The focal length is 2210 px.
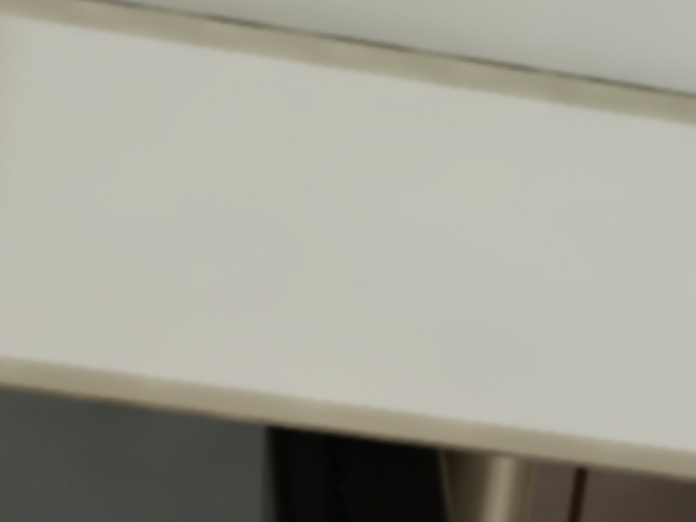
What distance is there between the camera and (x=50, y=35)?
9.7cm

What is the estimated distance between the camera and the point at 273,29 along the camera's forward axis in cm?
10.0

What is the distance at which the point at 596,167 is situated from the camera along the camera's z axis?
0.338 ft

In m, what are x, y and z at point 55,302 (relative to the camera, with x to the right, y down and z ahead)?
(-0.013, 0.002, 0.097)

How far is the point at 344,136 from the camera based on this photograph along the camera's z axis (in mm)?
100

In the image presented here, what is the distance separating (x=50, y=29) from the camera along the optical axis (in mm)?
97

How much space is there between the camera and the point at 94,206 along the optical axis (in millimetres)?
98

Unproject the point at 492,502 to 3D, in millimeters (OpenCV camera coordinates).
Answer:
(12, 20, 182)

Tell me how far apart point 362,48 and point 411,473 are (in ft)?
0.150

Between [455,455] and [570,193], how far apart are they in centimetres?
8.2

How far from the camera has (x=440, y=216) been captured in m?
0.101

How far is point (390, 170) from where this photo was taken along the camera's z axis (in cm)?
10.1

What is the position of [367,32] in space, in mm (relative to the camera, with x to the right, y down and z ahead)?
(1, -15, 144)

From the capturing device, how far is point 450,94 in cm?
10.1
